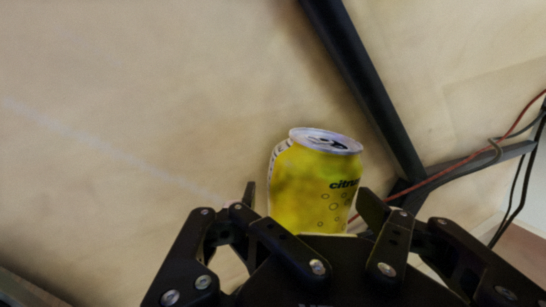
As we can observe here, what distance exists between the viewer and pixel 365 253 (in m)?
0.084

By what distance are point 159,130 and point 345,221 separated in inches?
6.05

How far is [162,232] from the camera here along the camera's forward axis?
16.2cm

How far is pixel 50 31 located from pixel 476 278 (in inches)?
9.55

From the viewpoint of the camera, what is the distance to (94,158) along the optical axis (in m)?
0.124

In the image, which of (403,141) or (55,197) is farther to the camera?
(403,141)

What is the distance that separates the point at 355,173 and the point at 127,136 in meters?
0.155

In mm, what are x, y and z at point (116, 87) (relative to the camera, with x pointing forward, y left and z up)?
(113, 95, 40)

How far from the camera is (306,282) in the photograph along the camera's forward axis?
6.6 centimetres

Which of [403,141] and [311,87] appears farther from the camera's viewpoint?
[403,141]

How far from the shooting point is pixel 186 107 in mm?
130

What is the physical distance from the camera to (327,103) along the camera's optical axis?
0.544 feet

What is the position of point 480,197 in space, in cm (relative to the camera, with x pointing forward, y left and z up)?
(36.7, -41.0, -8.8)

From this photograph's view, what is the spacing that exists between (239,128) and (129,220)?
0.114 meters

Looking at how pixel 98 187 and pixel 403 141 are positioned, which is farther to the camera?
pixel 403 141

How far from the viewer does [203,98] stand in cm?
13.1

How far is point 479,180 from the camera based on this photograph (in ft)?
1.090

